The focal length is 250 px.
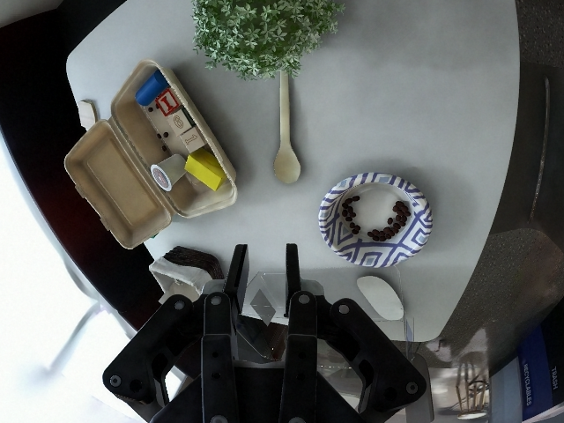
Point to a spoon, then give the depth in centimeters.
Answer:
[286, 170], 33.9 centimeters

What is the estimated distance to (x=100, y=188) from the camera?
406 millimetres

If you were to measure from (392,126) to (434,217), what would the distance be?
0.460 ft

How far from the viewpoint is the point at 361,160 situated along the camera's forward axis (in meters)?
0.298

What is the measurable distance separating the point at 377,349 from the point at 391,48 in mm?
266

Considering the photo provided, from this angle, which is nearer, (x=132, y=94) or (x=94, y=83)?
(x=132, y=94)

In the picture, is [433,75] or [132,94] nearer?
[433,75]

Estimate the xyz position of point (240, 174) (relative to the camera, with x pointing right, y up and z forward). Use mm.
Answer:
(-63, 56, 373)

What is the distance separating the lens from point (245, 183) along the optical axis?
38.1 cm

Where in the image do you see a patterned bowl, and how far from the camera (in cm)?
(366, 187), 31.6 cm

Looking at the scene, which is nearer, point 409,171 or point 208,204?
point 409,171

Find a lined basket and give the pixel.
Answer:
[183, 269]

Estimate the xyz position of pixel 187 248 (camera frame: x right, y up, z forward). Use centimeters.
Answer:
(-21.8, -8.4, 55.0)

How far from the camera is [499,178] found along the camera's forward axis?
9.31 inches

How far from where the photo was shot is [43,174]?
65.2 centimetres

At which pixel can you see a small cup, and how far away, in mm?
(161, 175), 354 mm

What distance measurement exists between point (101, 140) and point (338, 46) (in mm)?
419

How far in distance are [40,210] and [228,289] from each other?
1.095 meters

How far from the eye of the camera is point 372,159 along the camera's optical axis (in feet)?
0.959

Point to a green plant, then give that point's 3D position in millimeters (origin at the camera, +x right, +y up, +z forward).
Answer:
(260, 18), at (-14, 138, 144)

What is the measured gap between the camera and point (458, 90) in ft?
0.672

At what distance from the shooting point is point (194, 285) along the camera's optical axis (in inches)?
17.77
